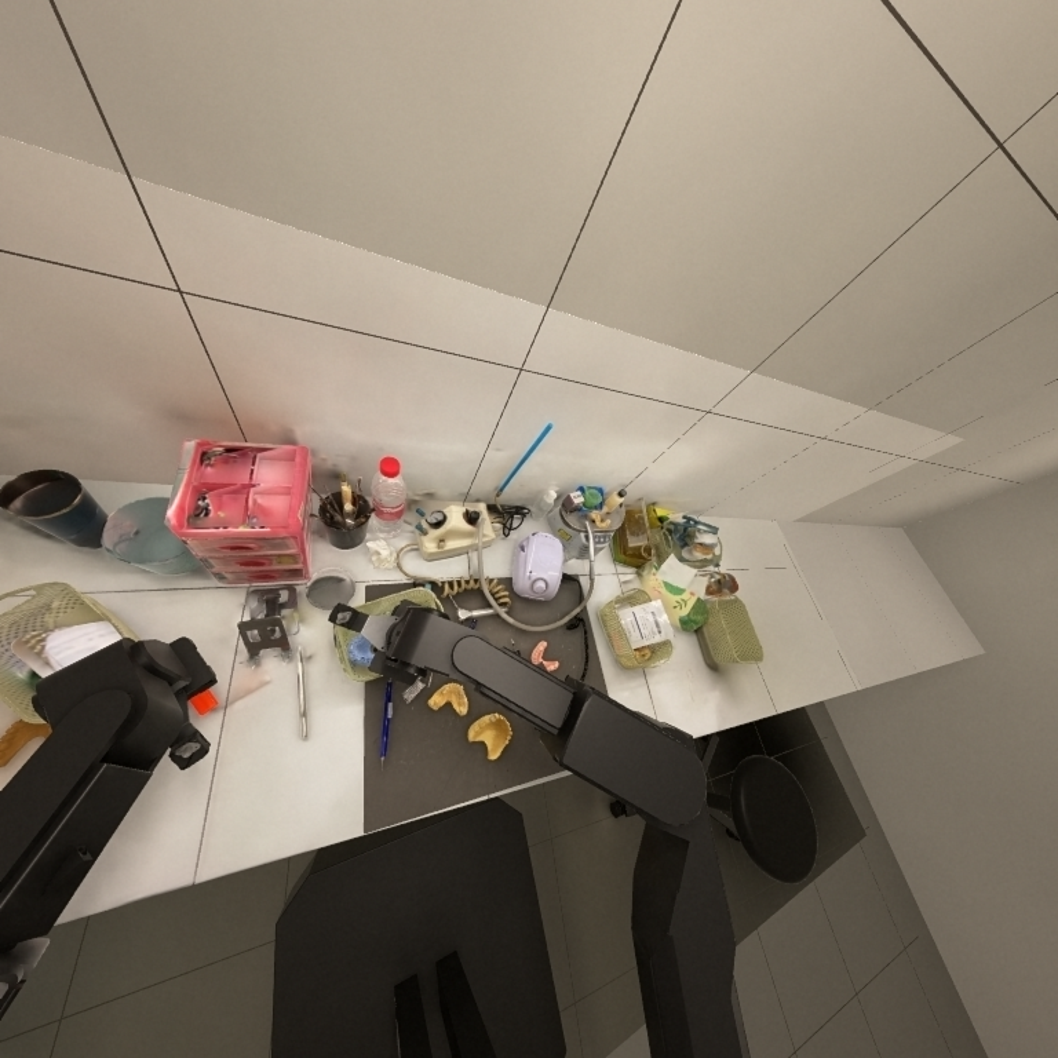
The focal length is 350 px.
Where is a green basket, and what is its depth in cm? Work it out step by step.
Location: (734, 621)
Endpoints: (718, 598), (742, 663)
Span in pixels = √((742 - 718)² + (663 - 598)²) = 69 px
True span ≈ 17.4 cm
Depth = focal length · true span / span in pixels = 350 · 17.4 / 69 = 88.3 cm
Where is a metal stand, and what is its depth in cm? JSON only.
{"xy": [266, 623], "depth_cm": 56.0}
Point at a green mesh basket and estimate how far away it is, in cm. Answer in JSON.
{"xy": [608, 621], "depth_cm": 82.1}
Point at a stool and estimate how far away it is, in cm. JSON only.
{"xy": [769, 795], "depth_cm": 110.9}
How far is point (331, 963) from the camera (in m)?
0.78
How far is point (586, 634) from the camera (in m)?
0.83
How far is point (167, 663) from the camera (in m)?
0.37
